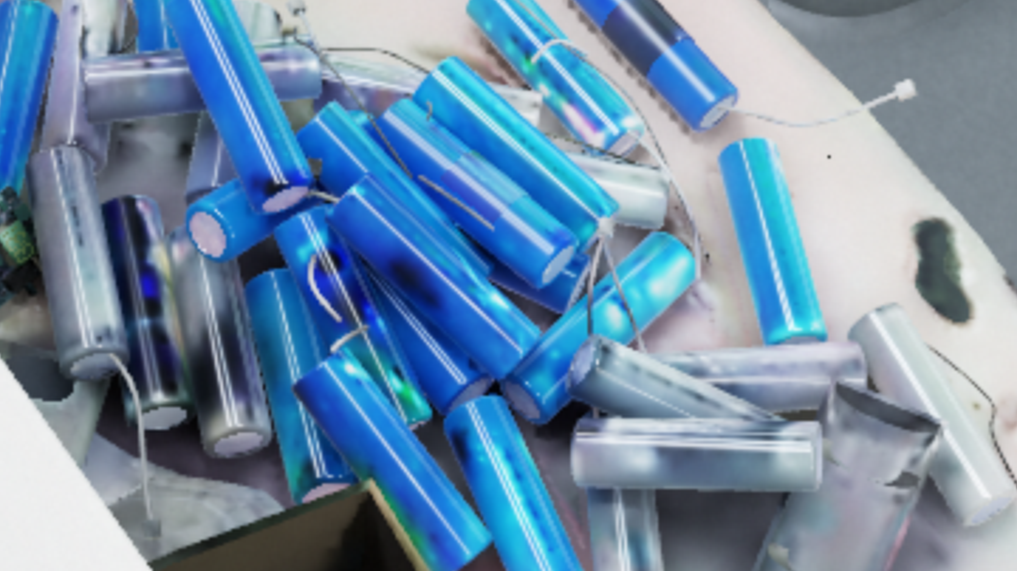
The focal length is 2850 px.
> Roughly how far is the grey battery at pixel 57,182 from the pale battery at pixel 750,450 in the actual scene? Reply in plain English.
The segment joining the grey battery at pixel 57,182 and the pale battery at pixel 750,450 has a length of 7.8 inches.
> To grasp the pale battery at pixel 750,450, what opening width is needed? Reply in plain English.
In reality, the pale battery at pixel 750,450 is 0.7 inches wide.
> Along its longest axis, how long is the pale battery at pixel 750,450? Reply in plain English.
In real life, the pale battery at pixel 750,450 is about 2.6 inches long.
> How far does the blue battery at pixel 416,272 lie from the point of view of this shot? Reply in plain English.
The blue battery at pixel 416,272 has a depth from the camera of 29.5 inches.
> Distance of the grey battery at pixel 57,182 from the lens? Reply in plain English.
The grey battery at pixel 57,182 is at a depth of 29.9 inches.
